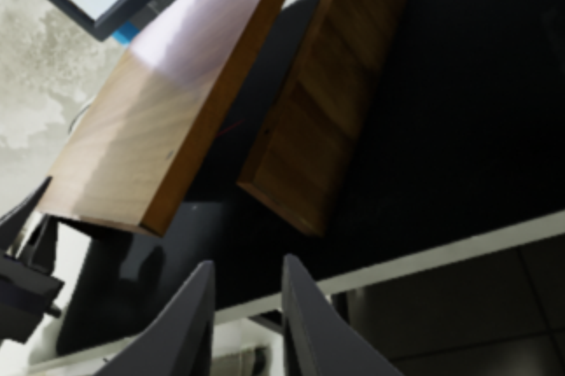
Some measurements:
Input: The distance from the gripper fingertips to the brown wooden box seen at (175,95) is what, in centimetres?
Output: 12.5
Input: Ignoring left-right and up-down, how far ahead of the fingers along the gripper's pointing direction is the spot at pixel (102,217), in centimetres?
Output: 7.4
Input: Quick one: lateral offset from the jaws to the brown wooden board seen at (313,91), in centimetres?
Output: right by 3.4
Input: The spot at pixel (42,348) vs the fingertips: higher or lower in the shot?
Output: lower
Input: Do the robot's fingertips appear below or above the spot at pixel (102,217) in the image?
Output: below
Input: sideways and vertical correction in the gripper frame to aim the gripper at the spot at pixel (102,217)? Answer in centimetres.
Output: left by 6.8; down by 3.6
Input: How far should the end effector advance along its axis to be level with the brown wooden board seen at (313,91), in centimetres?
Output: 15.2
